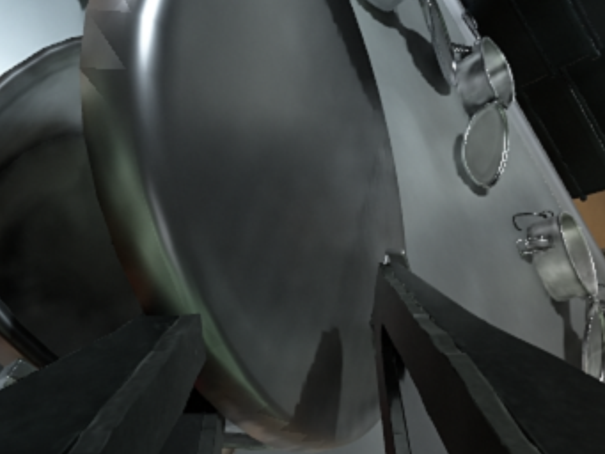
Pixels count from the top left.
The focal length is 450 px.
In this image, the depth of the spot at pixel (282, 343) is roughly 3.4 inches.
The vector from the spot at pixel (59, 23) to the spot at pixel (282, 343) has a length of 14.9 inches.
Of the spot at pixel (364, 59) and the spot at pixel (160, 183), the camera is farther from the spot at pixel (364, 59).
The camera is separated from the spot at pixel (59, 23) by 14.1 inches.
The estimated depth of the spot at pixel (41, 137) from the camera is 7.0 inches.
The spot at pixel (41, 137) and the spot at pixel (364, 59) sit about 5.1 inches from each other.
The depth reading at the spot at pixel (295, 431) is 3.7 inches.
